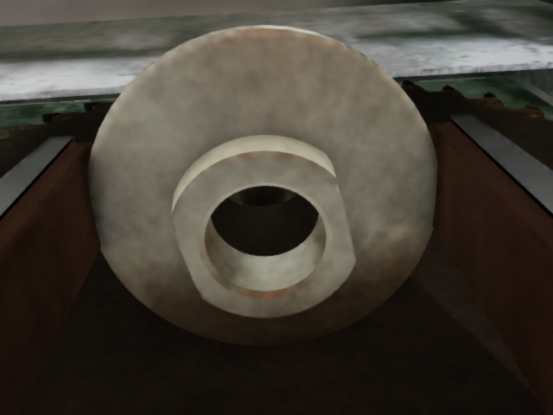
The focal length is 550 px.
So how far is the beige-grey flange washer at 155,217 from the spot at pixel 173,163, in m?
0.009 meters
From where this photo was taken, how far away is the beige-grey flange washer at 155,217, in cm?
Roughly 7.8 centimeters.
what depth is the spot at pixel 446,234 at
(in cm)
Estimated at 7.7 centimeters.
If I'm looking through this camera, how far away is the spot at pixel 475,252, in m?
It's 0.067 meters away.
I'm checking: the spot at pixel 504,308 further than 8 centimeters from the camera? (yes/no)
No
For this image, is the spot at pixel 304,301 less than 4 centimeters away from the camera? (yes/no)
No
